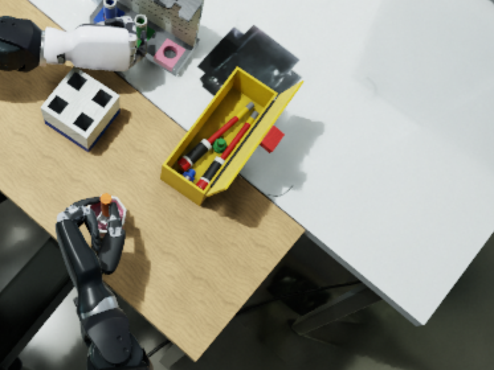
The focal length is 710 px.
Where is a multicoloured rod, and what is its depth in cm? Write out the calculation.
Pixel: (196, 151)
Opposite edges: (178, 168), (254, 103)
Size in pixels = sqrt((254 - 178)^2 + (168 - 103)^2) = 100 px
Physical size ≈ 17.4 cm
Depth = focal length * physical size / size in pixels = 710 * 17.4 / 100 = 123.5 cm
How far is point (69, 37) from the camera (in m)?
1.074
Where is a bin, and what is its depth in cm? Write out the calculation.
Pixel: (243, 86)
Opposite edges: (187, 198), (270, 88)
Size in pixels = sqrt((270 - 187)^2 + (198 - 88)^2) = 138 px
Physical size ≈ 22.5 cm
Depth = focal length * physical size / size in pixels = 710 * 22.5 / 138 = 115.8 cm
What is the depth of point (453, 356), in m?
1.868
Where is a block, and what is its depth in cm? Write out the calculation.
Pixel: (65, 111)
Opposite edges: (62, 136), (98, 81)
Size in pixels = sqrt((98 - 62)^2 + (136 - 81)^2) = 66 px
Physical size ≈ 10.9 cm
Depth = focal length * physical size / size in pixels = 710 * 10.9 / 66 = 117.3 cm
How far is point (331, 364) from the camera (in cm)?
184.2
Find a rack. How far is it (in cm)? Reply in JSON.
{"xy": [170, 28], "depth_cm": 120.7}
